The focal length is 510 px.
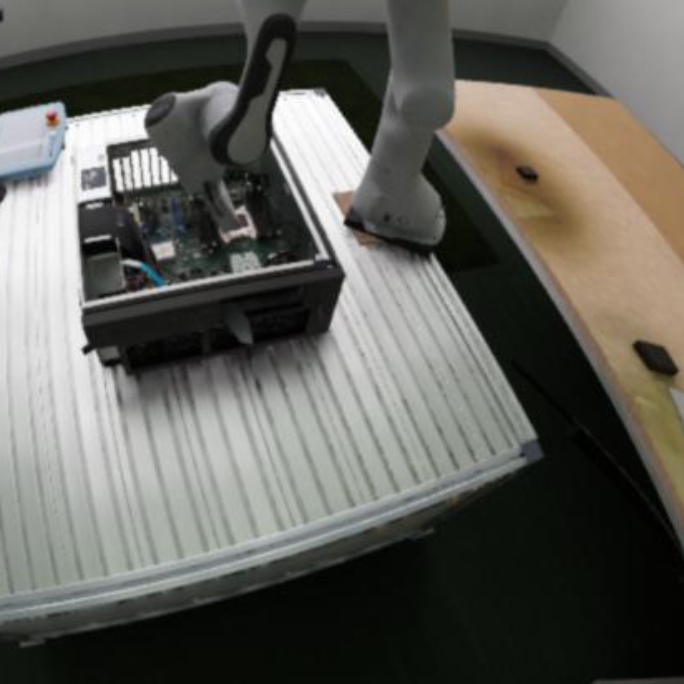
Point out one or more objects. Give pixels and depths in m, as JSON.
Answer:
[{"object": "pendant", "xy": [34, 135], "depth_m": 1.043}]

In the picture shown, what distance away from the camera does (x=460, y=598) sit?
4.673ft

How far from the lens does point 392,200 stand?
3.367 feet

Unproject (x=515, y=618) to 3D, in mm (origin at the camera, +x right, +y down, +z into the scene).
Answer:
(562, 889, 1411)

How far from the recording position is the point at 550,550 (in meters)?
1.557

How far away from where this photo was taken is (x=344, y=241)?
42.72 inches

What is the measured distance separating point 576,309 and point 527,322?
92.9cm

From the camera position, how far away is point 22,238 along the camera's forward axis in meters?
0.928

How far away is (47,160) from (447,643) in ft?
5.622

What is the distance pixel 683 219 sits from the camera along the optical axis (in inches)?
62.12

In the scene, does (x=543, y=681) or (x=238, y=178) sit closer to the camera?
(x=238, y=178)

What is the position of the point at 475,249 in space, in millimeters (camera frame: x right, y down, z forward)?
(617, -422, 2264)

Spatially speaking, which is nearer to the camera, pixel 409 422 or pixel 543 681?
pixel 409 422

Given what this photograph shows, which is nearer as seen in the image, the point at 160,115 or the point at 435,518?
the point at 160,115

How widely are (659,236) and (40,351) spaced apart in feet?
5.861

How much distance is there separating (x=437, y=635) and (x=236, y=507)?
0.987 m

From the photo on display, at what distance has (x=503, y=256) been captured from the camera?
7.495ft

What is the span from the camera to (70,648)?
1.116 m
